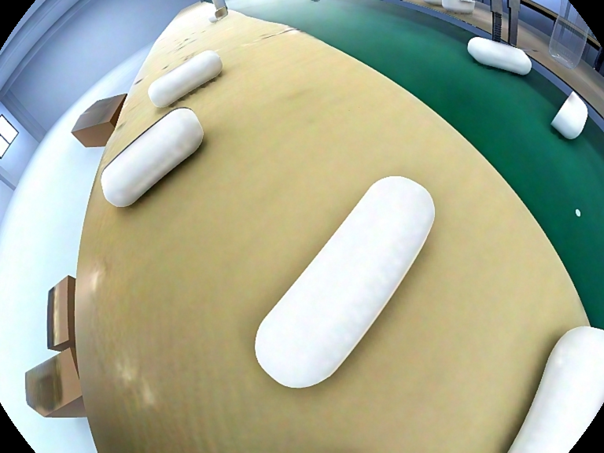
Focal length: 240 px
Can you tell how far the surface at <217, 340> is from the camera? I need it in cm. Just the number.
11.3
Can you tell how far the surface at <260, 445> is from the camera? I need it in cm. Just the number.
8.3
Can you tell how far the surface at <430, 389> is from the camera? I need it in cm. Just the number.
8.2
Can you tell how far the surface at <366, 72> is from the camera? I need it in cm. Just the number.
20.2
